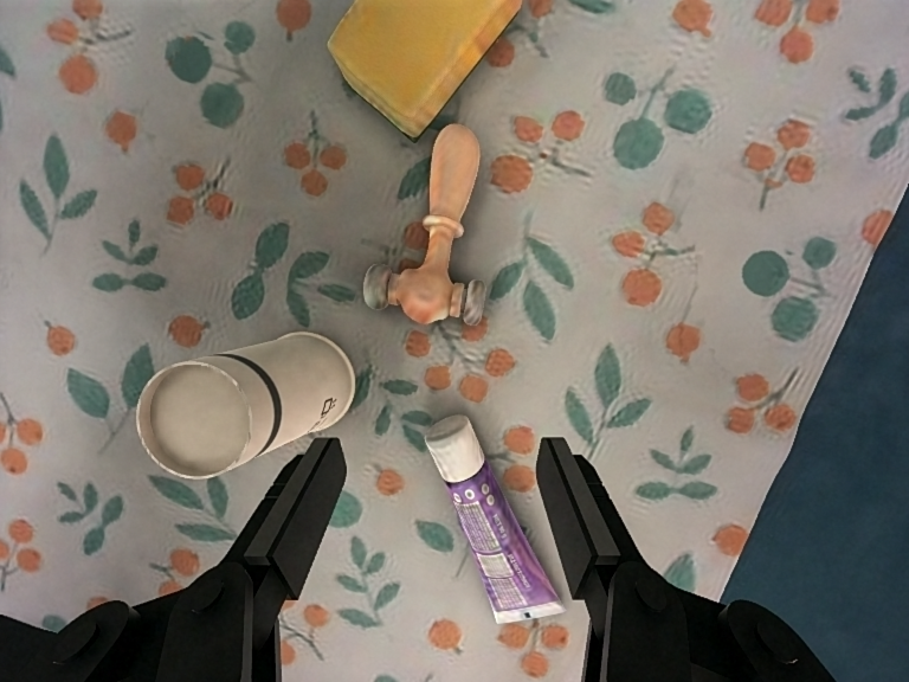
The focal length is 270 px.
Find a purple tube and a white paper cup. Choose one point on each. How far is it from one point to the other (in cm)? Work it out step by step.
Purple tube: pixel (503, 580), depth ≈ 18.6 cm
White paper cup: pixel (244, 424), depth ≈ 12.3 cm
Difference across the image ≈ 18.1 cm
Depth difference = 18.6 − 12.3 = 6.3 cm
Distance = √(difference across the image² + depth difference²) = √(18.1² + 6.3²) = 19.2 cm
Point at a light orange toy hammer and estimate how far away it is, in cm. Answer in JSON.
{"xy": [451, 184], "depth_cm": 16.6}
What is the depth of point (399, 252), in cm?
19.8
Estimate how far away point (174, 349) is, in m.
0.21
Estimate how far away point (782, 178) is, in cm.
18.8
